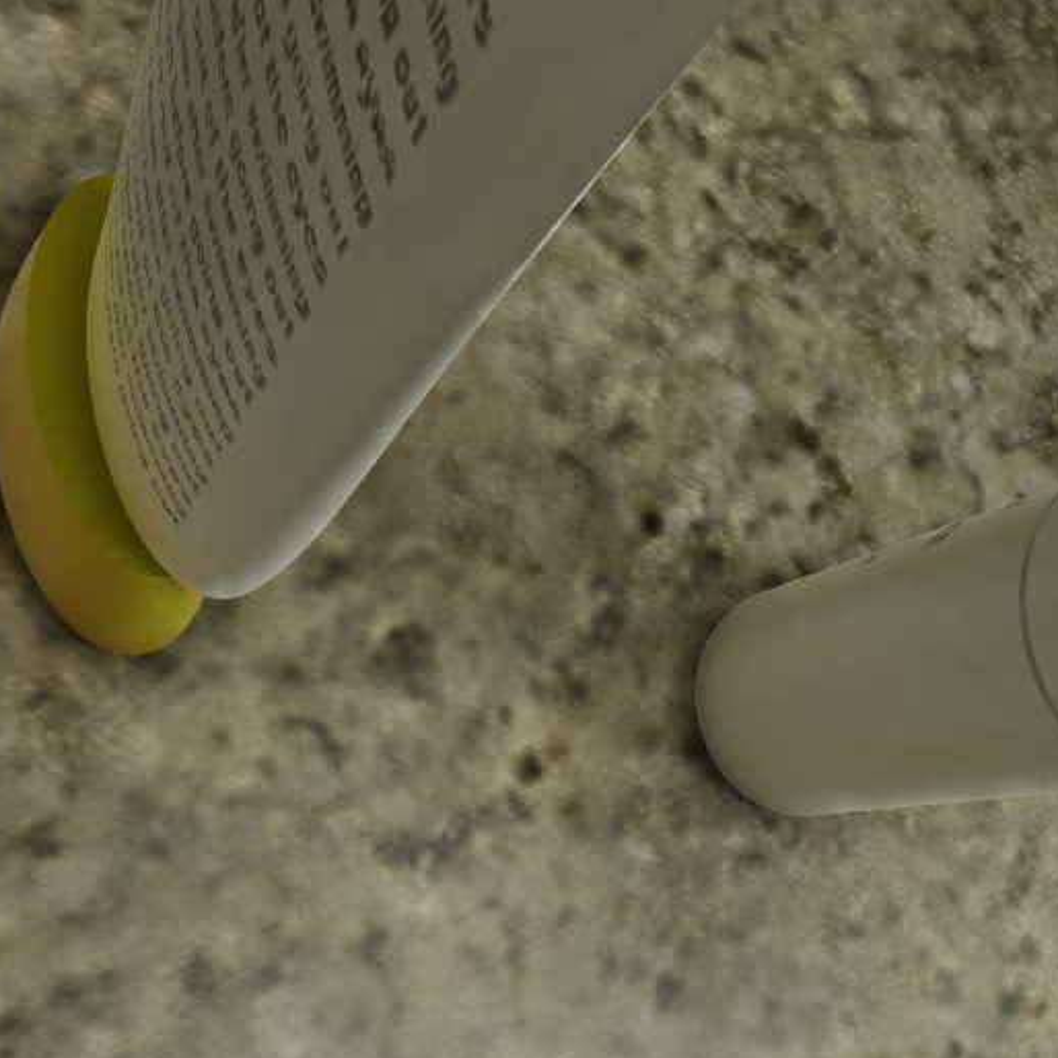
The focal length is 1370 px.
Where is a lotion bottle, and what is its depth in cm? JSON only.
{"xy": [1009, 684], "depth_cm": 15.1}
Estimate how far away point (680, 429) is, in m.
0.219
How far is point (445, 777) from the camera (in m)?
0.194
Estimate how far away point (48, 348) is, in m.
0.153
